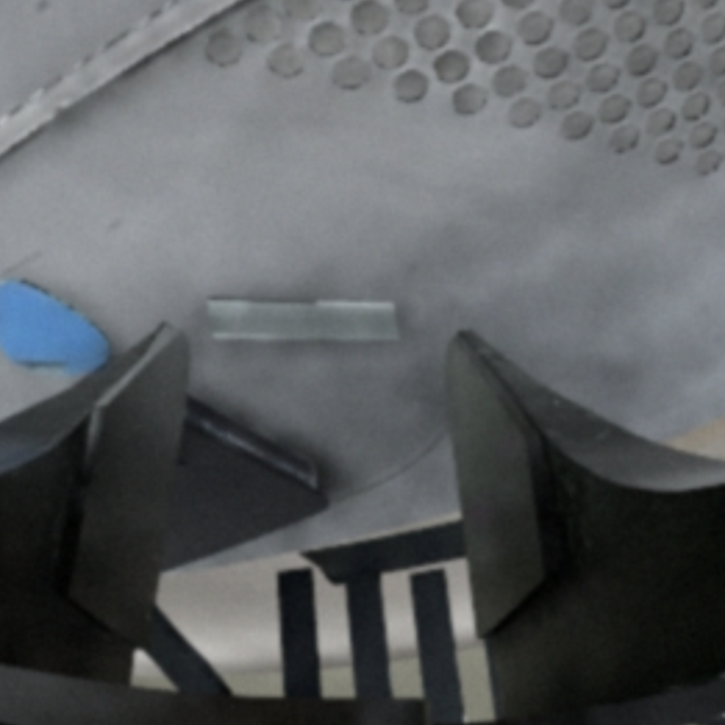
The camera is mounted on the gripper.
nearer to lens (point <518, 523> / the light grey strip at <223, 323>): point <518, 523>
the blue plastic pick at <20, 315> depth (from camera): 150 mm
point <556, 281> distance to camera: 151 mm
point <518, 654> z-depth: 107 mm
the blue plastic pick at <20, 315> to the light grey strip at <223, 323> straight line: 50 mm
